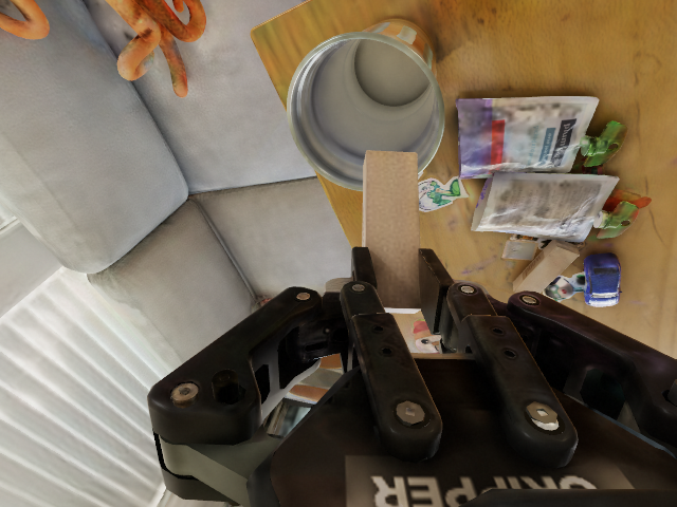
**Question:** what is the distance from camera to the blue toy car at column 607, row 277 minus the distance to the beige block at column 398, row 251
Don't use digits.
**Answer:** twenty centimetres

**Question:** Guess how far the food pouch at column 518, row 124 is from the lens. Don't use digits.
**Answer:** thirty centimetres

**Question:** depth of the spot at pixel column 175, row 452
Don't use digits.
**Answer:** eight centimetres

**Question:** Let me know the depth of the wooden block at column 556, row 255. Don't use digits.
**Answer:** thirty-eight centimetres

**Question:** Find the distance between the spot at pixel column 333, row 314 and the camera. Don't use digits.
**Answer:** twelve centimetres

